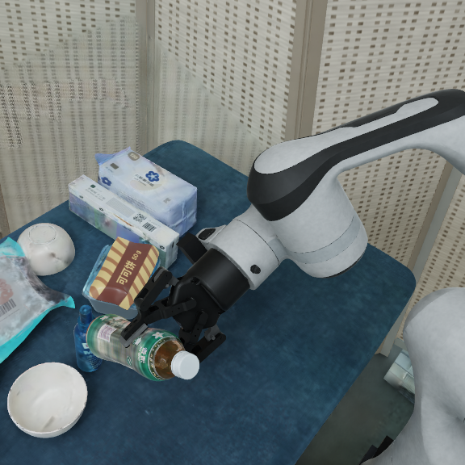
[request] the round bowl at pixel <51, 403> how wide
Use centimetres. A rough figure will do.
[reply] 12 cm
[request] Find which of the round bowl at pixel <51, 403> and the tea bottle at pixel <156, 363> lies farther from the camera.
[reply] the round bowl
